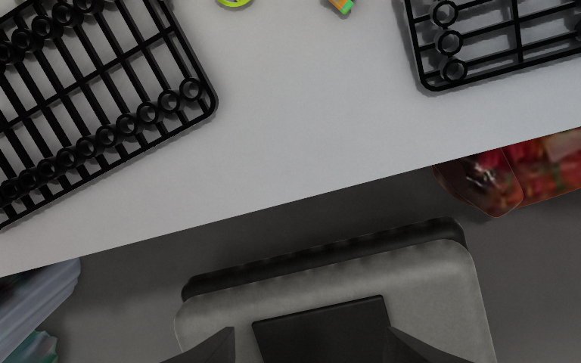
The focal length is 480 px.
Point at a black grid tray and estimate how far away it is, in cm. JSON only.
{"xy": [36, 38], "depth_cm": 27.7}
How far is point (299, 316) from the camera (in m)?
0.698
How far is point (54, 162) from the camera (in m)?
0.290
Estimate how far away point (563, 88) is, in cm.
25.8
